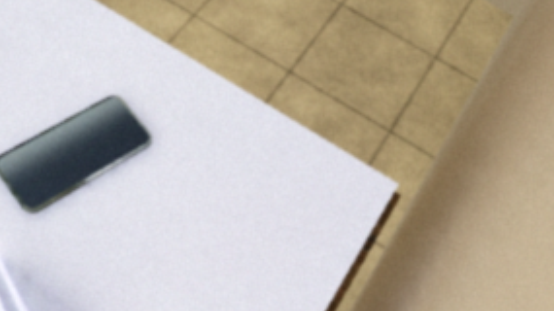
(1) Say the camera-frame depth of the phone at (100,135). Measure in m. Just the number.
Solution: 0.918
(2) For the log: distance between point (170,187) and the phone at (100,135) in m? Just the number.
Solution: 0.101
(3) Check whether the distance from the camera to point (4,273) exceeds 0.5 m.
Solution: yes
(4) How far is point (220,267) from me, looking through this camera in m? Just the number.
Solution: 0.877
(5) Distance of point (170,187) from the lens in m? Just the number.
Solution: 0.913
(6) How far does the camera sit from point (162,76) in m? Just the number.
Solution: 0.988
